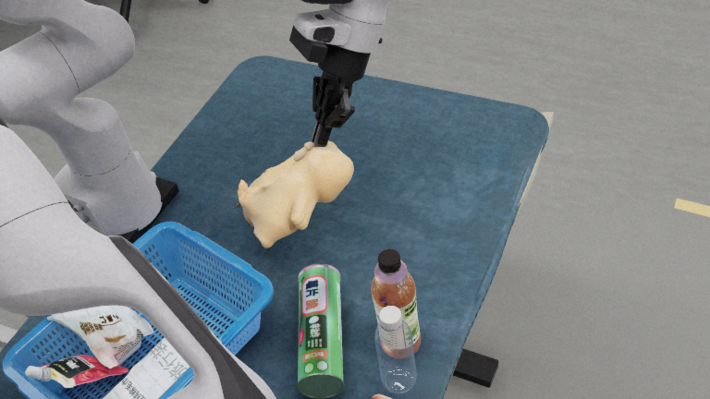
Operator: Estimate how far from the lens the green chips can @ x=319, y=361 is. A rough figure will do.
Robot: 4 ft
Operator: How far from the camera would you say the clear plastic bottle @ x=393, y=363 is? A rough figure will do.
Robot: 4 ft
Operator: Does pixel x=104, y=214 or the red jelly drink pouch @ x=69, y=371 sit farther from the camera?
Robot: pixel x=104, y=214
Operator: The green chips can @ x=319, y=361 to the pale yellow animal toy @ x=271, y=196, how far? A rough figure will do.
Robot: 1 ft
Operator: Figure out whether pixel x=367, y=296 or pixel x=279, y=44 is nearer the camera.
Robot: pixel x=367, y=296
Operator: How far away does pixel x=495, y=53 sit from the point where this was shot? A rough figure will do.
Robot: 10 ft
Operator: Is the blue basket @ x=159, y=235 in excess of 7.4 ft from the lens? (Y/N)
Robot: N
